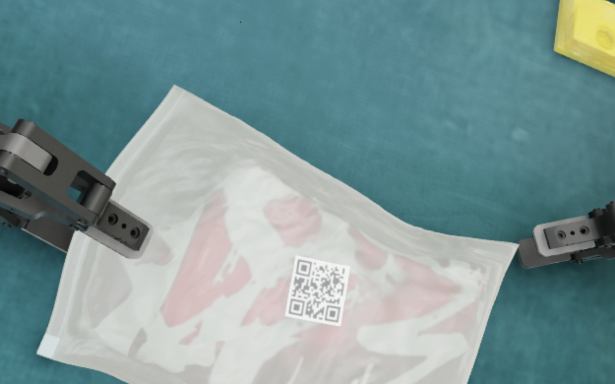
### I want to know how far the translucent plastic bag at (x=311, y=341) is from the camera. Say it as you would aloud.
forty centimetres

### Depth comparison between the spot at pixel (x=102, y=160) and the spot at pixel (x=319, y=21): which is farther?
the spot at pixel (x=319, y=21)

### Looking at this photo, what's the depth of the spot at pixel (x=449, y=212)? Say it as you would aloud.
fifty-two centimetres

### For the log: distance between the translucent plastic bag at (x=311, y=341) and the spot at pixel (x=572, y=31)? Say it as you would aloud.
thirty-nine centimetres

